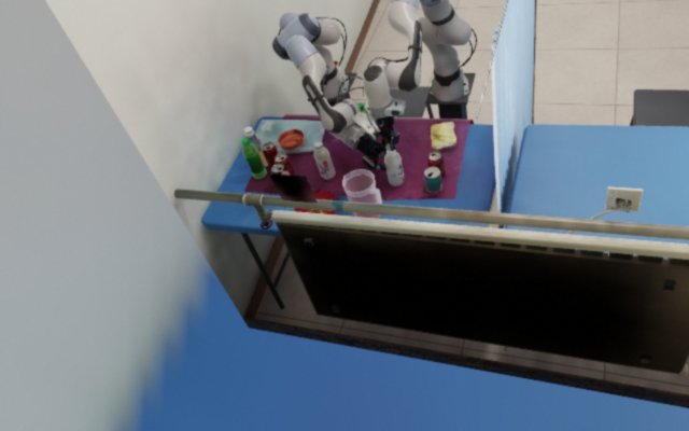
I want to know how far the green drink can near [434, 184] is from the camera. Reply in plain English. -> It's 2.31 m away.
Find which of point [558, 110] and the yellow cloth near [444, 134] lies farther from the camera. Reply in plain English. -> Point [558, 110].
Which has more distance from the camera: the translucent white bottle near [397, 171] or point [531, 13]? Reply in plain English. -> Point [531, 13] is farther.
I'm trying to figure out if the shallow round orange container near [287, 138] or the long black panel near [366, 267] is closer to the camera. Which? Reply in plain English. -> Should be the long black panel.
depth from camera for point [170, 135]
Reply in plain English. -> Point [170, 135] sits about 2.33 m away.
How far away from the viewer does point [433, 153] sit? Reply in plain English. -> Maybe 2.35 m.
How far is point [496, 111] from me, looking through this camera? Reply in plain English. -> Close to 1.97 m.
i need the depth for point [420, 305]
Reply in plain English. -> 2.38 m, roughly.
